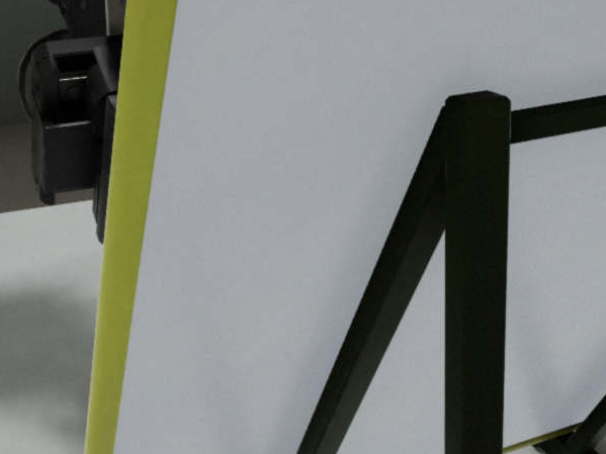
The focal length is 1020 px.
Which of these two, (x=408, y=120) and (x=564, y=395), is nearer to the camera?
(x=408, y=120)

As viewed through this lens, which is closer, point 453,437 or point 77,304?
point 453,437

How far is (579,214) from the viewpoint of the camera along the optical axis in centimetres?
28.2

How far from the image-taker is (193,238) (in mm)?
216

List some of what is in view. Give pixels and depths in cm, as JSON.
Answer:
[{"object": "black whiteboard stand", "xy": [445, 183], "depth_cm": 21.4}]

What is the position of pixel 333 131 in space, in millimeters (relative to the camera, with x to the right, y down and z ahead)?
(6, -19, 206)

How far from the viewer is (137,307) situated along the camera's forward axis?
22.9cm

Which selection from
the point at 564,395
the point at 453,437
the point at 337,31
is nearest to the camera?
the point at 337,31

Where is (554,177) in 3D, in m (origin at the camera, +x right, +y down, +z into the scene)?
(0.064, -0.013, 0.259)

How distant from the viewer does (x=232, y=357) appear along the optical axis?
26.6cm

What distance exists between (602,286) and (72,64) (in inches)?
7.23

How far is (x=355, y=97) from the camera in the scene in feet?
0.657

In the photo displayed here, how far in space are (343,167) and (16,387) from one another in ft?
1.091

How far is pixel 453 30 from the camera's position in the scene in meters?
0.196

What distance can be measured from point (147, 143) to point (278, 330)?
93 mm

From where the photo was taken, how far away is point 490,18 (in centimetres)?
19.8

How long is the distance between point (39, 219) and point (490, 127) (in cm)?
50.9

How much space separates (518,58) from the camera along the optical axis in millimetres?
212
